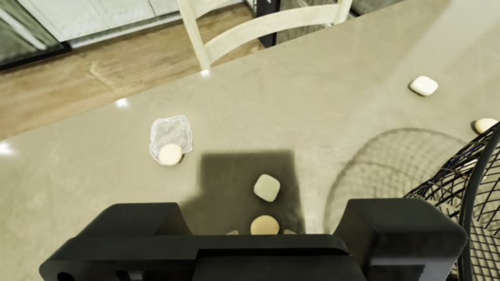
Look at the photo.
claw tip to the gummy sweet at (172, 155) distance: 12 cm
Image-frame vertical shift to point the fingers at the plastic wrapper at (170, 133): up
forward gap from fingertips along the gripper's axis to the spot at pixel (431, 137): 9 cm
the spot at pixel (361, 34) or the spot at pixel (193, 184) closer to end-of-arm tool: the spot at pixel (193, 184)
